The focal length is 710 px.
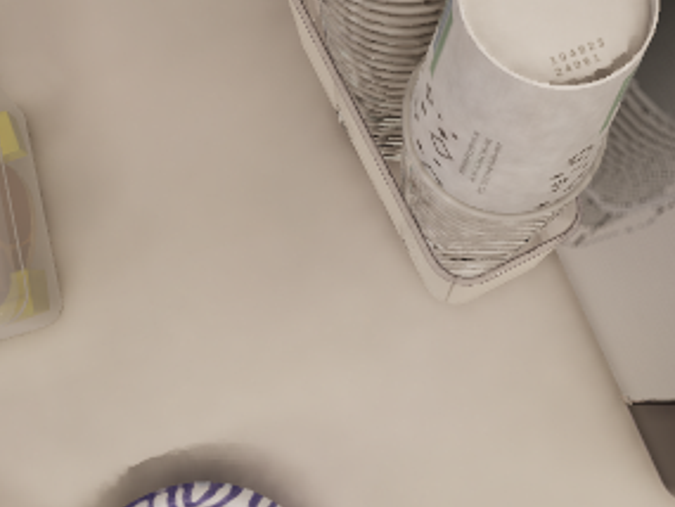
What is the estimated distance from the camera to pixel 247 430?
48.1 centimetres

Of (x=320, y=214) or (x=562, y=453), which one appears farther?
(x=320, y=214)

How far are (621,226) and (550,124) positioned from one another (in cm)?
16.5

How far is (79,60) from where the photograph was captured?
0.543 metres

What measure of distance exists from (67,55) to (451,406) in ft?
1.189

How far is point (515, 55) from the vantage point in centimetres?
19.5

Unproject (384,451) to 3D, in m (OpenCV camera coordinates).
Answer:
(0.033, 0.126, 0.470)

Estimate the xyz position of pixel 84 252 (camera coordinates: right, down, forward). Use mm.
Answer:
(-160, -3, 514)

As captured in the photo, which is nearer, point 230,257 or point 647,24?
point 647,24

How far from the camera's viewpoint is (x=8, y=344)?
50.7cm

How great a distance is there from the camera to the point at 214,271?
504 millimetres

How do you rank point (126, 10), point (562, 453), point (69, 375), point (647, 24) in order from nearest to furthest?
point (647, 24) < point (562, 453) < point (69, 375) < point (126, 10)

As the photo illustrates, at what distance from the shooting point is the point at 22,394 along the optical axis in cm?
49.9

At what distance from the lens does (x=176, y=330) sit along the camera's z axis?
498mm

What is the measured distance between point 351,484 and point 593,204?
233mm

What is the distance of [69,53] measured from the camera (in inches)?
21.46

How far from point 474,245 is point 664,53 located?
14.4cm

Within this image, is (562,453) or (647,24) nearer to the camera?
(647,24)

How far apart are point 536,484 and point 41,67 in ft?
1.451

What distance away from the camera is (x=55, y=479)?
487 mm

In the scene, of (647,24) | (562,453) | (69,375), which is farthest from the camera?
(69,375)

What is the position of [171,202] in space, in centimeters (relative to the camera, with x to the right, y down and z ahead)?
(-10.7, -3.6, 51.6)

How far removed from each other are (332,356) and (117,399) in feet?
0.440
